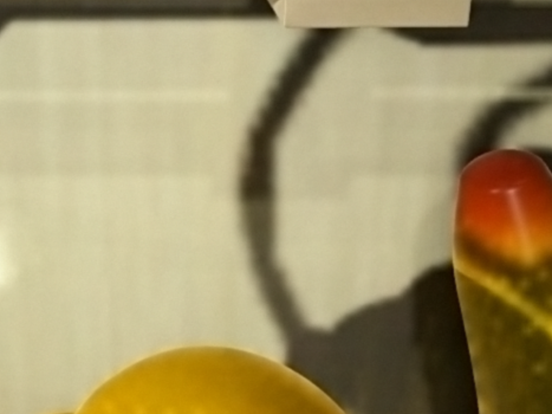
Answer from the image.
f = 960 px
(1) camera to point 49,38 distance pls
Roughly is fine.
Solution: 0.20 m
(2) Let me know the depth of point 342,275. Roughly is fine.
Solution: 0.23 m
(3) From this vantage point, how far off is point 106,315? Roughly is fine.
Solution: 0.23 m
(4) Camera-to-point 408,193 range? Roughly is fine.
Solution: 0.23 m
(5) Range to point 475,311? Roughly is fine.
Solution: 0.21 m
